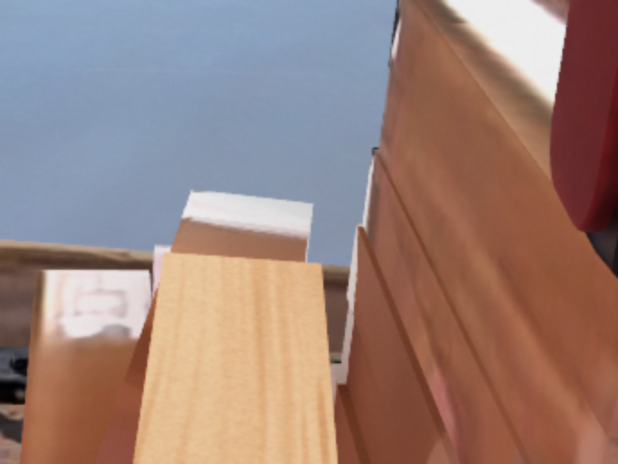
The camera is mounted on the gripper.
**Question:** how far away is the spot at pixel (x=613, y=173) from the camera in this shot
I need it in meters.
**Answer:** 0.140 meters, roughly.

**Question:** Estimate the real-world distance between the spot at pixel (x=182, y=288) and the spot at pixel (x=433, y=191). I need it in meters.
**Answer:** It comes to 0.074 meters.

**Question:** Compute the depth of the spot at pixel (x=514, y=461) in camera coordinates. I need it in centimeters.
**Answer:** 27.3 centimeters from the camera.

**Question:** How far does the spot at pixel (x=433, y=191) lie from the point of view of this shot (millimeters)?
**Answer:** The spot at pixel (x=433, y=191) sits about 341 millimeters away.

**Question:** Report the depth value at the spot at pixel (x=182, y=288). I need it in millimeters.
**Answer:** Approximately 315 millimeters.

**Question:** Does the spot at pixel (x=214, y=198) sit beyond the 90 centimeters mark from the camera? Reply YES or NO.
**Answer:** NO

